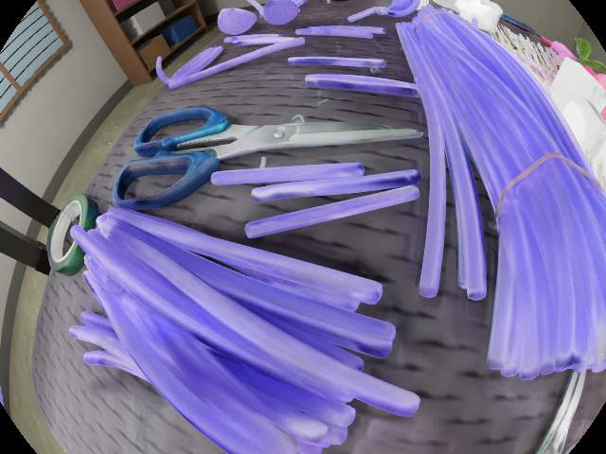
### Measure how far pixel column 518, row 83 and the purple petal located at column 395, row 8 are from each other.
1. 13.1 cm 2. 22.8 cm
2

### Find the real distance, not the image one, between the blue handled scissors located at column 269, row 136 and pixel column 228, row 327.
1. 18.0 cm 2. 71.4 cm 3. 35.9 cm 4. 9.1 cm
4

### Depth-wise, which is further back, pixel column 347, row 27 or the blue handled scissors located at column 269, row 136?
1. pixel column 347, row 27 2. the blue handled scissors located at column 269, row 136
1

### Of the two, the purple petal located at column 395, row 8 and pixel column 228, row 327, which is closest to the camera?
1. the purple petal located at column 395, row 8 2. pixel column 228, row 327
2

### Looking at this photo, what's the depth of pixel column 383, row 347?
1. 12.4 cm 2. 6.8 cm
2

